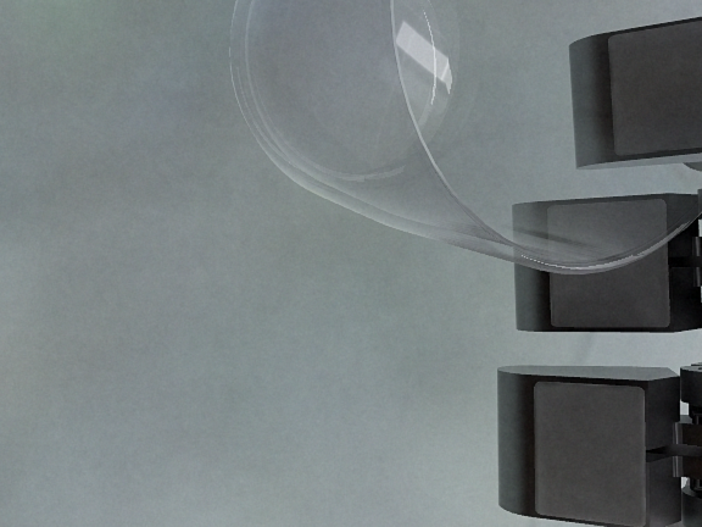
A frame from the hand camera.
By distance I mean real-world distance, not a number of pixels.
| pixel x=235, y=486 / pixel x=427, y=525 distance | 8.1 cm |
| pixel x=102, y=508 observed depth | 19.9 cm |
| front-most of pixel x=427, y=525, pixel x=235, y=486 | pixel x=235, y=486 |
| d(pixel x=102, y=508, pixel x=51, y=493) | 1.5 cm |
